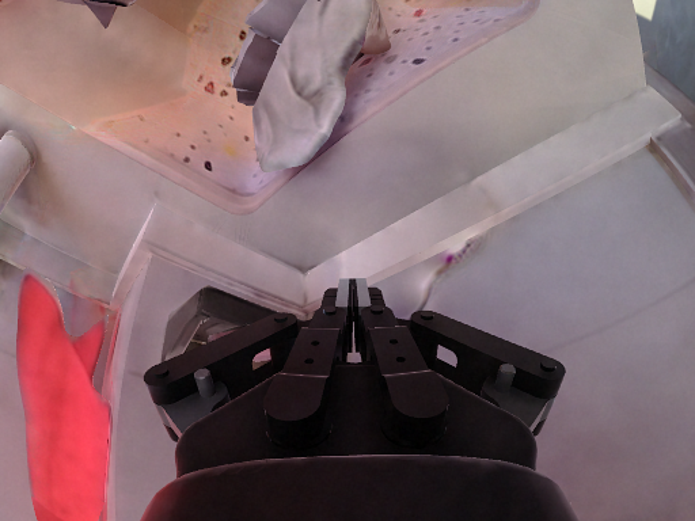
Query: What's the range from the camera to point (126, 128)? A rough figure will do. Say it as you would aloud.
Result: Twenty centimetres.
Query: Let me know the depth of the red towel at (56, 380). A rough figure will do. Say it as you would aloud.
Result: Seventeen centimetres.
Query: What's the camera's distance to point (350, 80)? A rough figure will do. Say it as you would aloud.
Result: Twenty-three centimetres.
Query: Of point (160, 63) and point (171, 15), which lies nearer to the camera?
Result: Point (171, 15).
